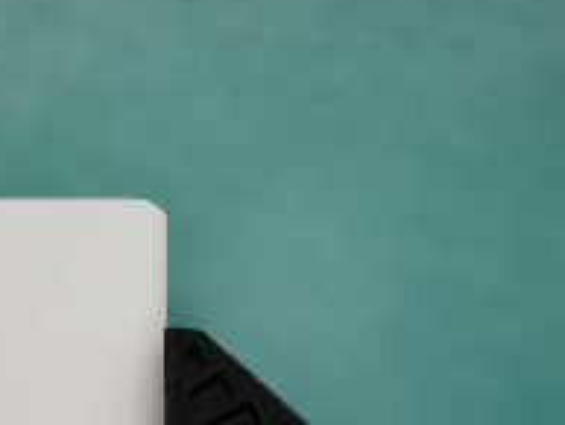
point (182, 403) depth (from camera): 7cm
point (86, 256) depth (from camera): 9cm
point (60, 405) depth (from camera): 8cm
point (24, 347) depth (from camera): 8cm
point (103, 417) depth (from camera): 8cm
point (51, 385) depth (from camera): 8cm
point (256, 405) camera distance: 7cm
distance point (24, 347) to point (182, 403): 2cm
